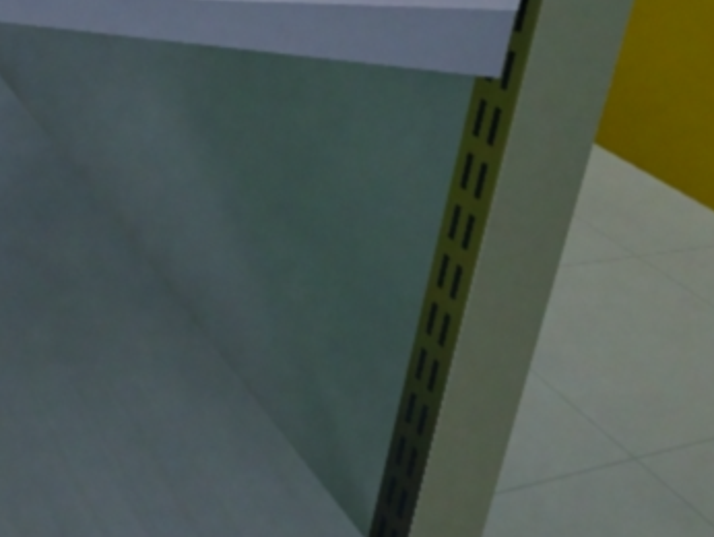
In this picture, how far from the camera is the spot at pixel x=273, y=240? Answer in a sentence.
I'd say 64.2 cm.

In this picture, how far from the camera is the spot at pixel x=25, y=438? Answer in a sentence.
I'd say 59.6 cm.

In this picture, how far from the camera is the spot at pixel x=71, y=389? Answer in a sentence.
I'd say 64.5 cm.

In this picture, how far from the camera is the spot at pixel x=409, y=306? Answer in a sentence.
I'd say 53.5 cm.

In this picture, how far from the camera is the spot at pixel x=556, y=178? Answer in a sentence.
I'd say 48.9 cm.

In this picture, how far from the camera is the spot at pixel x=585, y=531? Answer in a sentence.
I'd say 229.2 cm.

